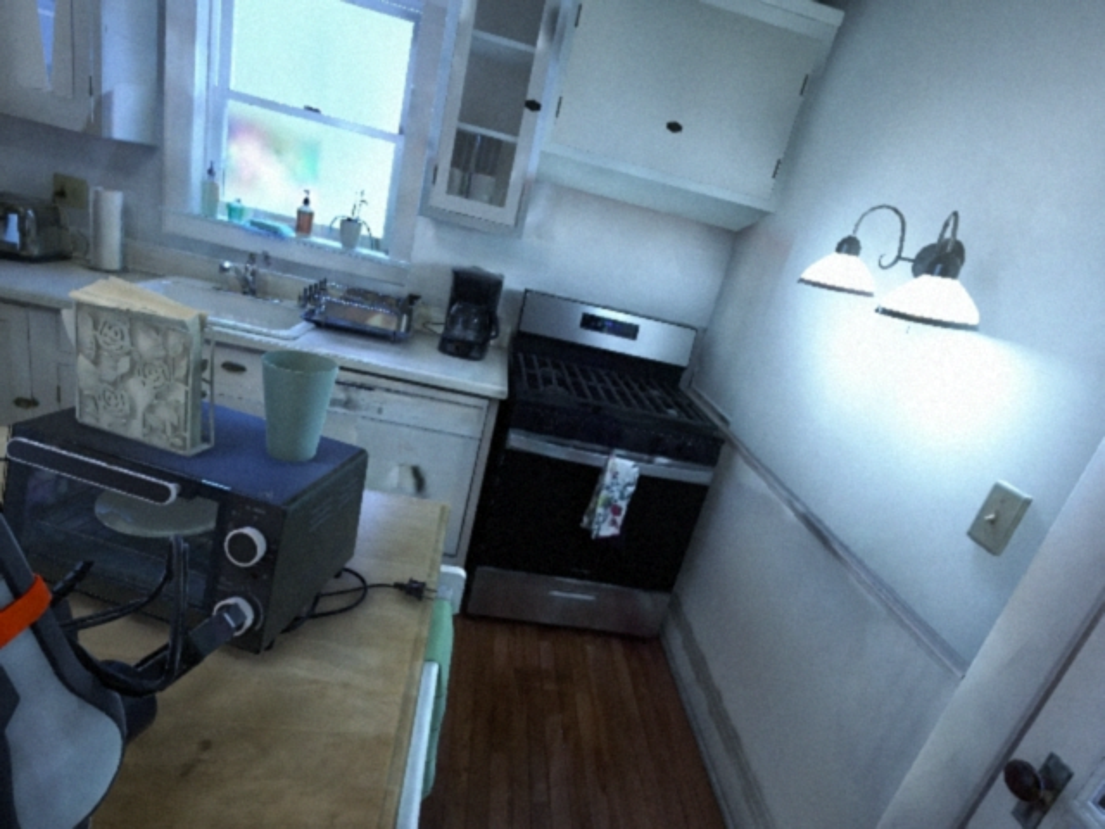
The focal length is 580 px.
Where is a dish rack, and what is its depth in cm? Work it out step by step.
Location: (353, 313)
Opposite edges: (302, 298), (414, 328)
Apparent size = sqrt((414 - 302)**2 + (328 - 298)**2) = 116 px
True size ~ 40.8 cm
Depth = focal length * true size / apparent size = 580 * 40.8 / 116 = 204.0 cm
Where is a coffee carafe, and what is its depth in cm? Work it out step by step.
Location: (460, 325)
Opposite edges: (447, 320), (498, 320)
Apparent size = 498 - 447 = 51 px
True size ~ 19.5 cm
Depth = focal length * true size / apparent size = 580 * 19.5 / 51 = 221.8 cm
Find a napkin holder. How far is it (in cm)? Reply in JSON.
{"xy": [145, 380], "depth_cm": 68.5}
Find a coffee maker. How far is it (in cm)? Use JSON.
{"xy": [477, 284], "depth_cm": 216.5}
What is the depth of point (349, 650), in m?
0.754
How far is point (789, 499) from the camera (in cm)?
169.8
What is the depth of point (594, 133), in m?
2.037
